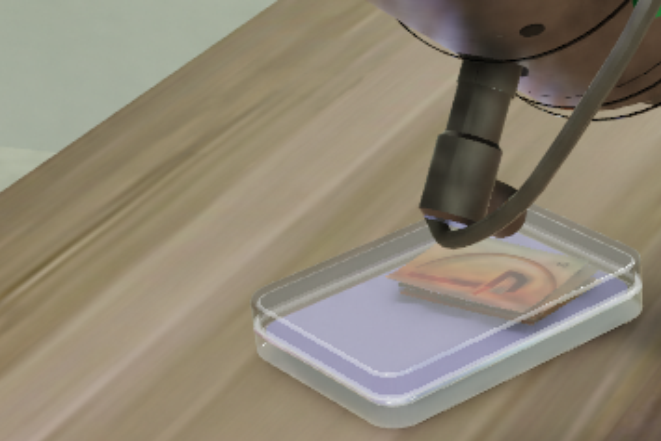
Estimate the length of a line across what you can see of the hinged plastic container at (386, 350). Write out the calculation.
True span ≈ 8.6 cm
Opposite edges: (290, 375), (614, 240)
Apparent span = √((614 − 290)² + (375 − 240)²) = 351 px
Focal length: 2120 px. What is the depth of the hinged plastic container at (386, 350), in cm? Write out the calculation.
Depth = focal length × true span ÷ apparent span = 2120 × 8.6 ÷ 351 = 51.9 cm
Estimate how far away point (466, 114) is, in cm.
34.8
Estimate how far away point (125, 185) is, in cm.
59.7
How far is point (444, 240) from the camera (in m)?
0.35
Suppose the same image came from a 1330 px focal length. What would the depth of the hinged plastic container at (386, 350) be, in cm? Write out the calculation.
Depth = focal length × true span ÷ apparent span = 1330 × 8.6 ÷ 351 = 32.6 cm
